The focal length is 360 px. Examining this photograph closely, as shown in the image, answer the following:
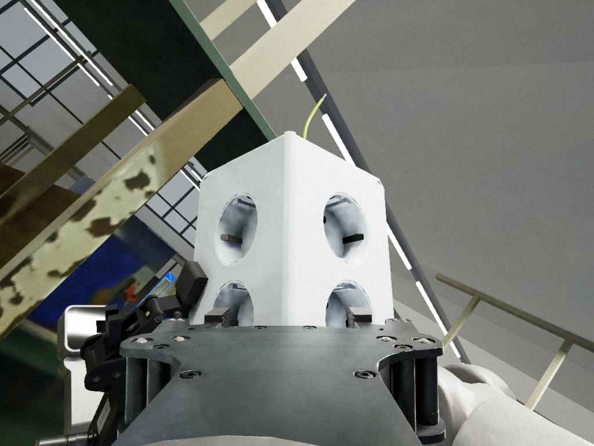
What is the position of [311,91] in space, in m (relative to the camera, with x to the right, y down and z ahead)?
(0.061, -0.542, 1.502)

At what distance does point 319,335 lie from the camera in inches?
4.27

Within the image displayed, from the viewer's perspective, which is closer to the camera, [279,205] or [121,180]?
[279,205]

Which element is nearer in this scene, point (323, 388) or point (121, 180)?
point (323, 388)

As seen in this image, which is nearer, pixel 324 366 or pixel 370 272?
pixel 324 366

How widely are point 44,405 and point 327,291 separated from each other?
2.254 ft

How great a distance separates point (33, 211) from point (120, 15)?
0.476m

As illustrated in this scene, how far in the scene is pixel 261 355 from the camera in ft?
0.295

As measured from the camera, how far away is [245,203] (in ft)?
0.683

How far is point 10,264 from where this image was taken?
1.157 feet

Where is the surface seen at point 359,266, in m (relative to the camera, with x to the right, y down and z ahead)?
(0.034, 0.023, 0.196)

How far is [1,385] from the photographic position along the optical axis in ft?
1.906

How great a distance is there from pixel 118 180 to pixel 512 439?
1.354 ft

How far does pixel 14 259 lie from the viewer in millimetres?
357

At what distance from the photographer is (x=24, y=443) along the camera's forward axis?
0.521 meters

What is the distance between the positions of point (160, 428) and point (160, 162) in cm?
36.6

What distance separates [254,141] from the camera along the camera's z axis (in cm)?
48.8
